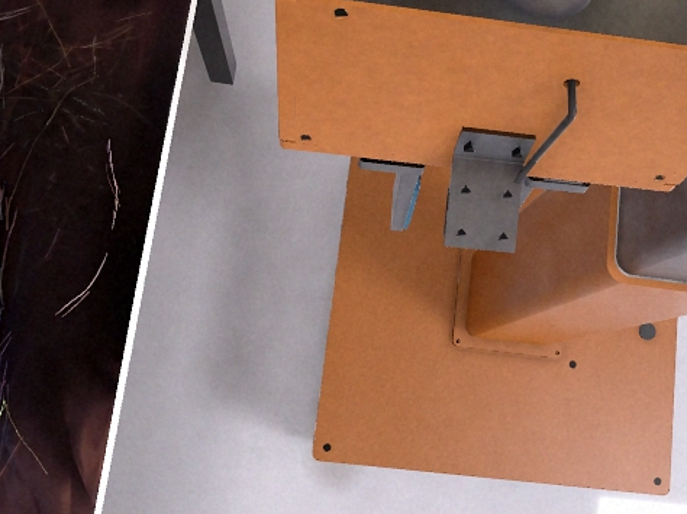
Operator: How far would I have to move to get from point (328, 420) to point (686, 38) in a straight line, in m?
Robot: 1.05 metres
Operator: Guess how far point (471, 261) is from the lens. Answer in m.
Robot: 1.27 metres
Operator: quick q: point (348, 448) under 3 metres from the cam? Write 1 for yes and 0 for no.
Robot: 1
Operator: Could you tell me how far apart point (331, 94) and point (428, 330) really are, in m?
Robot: 1.01 metres
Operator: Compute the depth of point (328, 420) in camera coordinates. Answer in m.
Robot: 1.24 metres
